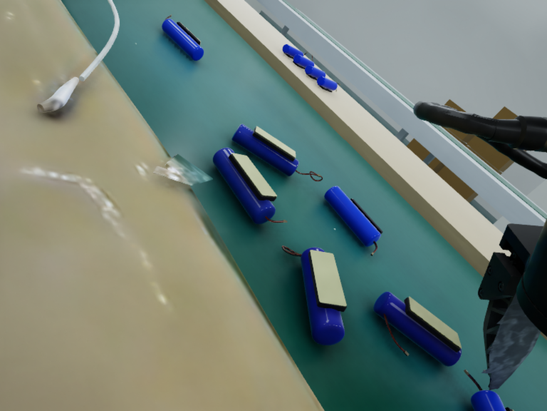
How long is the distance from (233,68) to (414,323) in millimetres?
427

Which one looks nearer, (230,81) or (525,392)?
(525,392)

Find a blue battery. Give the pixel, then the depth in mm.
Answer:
[486, 399], 234 mm

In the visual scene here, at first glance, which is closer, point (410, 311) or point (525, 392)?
point (410, 311)

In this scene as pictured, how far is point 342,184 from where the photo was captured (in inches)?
17.09

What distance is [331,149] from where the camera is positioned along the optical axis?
1.715 feet

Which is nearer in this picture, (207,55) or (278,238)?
(278,238)

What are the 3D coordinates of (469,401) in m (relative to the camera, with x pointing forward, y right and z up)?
(0.249, 0.130, -0.130)

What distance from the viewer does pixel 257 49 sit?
2.425 ft

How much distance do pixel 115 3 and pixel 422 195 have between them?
1.557 ft

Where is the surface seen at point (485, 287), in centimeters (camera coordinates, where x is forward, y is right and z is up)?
(23.1, 13.1, -5.0)

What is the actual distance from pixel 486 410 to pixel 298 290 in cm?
13.6

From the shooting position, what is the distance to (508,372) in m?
0.236

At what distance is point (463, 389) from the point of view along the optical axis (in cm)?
25.5

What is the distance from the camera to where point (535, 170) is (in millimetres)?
200

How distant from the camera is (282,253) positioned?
0.249 meters

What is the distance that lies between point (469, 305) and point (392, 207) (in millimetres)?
148

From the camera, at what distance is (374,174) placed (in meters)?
0.563
